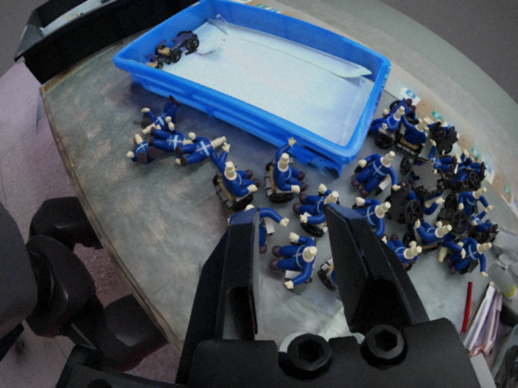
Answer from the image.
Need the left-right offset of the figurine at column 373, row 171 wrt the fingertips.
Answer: I'd say 0.107 m to the right.
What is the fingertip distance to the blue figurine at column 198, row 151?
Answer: I'd put it at 0.194 m.
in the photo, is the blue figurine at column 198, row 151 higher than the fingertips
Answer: Yes.
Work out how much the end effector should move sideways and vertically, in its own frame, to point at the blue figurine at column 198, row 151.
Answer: The gripper should go 0.085 m to the left and 0.036 m down.
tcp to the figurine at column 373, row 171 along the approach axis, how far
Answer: 0.146 m along the approach axis.
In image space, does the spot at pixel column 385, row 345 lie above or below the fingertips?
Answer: The spot at pixel column 385, row 345 appears below the fingertips in the 2D image.
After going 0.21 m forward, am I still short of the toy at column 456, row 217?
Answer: no
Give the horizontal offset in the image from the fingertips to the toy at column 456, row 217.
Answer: Approximately 0.209 m to the right.
